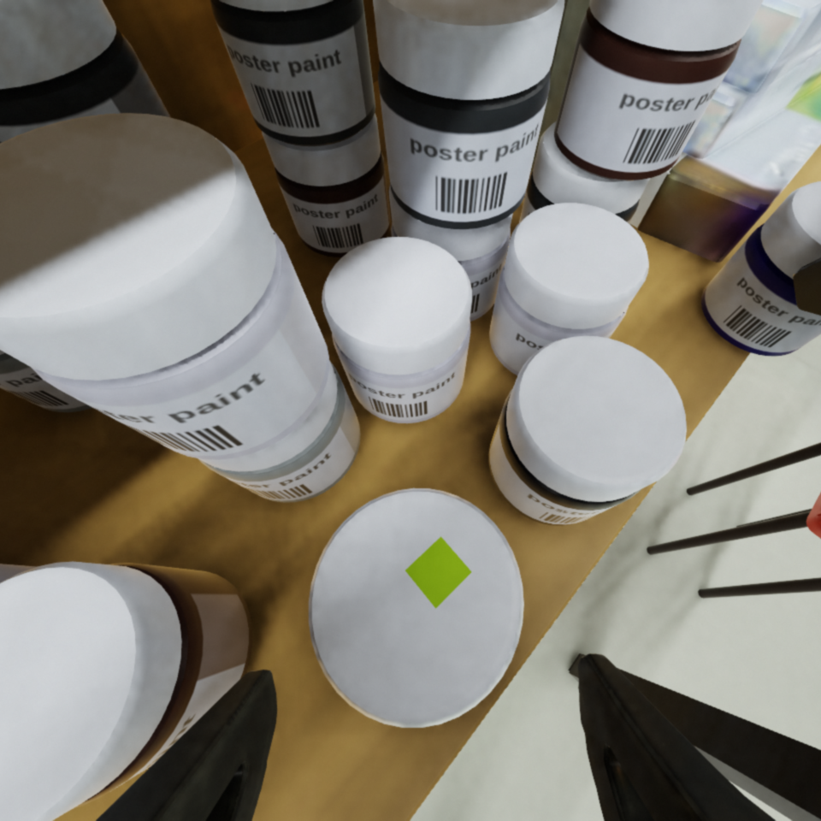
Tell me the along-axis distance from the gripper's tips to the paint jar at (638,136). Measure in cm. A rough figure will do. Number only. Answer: 8
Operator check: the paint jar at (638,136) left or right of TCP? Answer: right
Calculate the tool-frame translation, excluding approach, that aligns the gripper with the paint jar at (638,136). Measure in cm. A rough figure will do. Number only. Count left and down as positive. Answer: (-7, -13)
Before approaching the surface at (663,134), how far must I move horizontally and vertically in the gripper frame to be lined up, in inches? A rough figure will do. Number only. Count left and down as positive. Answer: (-3, -5)
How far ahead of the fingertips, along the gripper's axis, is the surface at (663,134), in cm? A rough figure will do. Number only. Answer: 8
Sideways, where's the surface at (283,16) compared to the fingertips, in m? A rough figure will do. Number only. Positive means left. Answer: +0.04
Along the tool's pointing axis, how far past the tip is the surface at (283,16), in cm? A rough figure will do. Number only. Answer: 8
